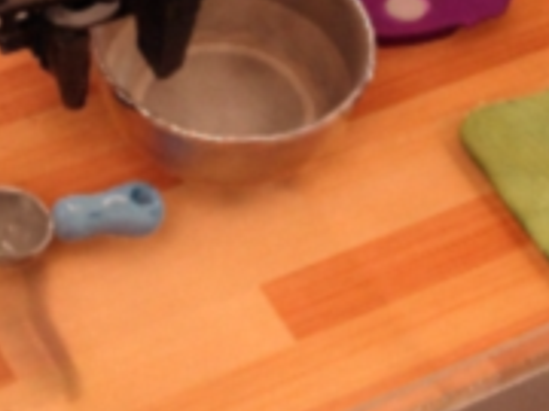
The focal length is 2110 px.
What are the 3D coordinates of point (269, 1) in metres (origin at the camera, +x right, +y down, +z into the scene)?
(-0.002, -0.090, 0.928)

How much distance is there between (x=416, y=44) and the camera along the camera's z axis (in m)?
0.947

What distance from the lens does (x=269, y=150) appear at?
84.8 cm

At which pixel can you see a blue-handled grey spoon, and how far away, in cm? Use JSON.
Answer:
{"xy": [19, 232], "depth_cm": 85.2}

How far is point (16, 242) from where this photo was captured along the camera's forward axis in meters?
0.851

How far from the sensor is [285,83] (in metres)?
0.924

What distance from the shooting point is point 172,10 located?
823mm

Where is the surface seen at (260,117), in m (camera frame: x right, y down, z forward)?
(-0.006, -0.038, 0.910)

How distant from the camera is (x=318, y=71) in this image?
36.32 inches

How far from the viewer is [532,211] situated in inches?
34.90

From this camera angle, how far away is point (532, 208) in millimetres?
888
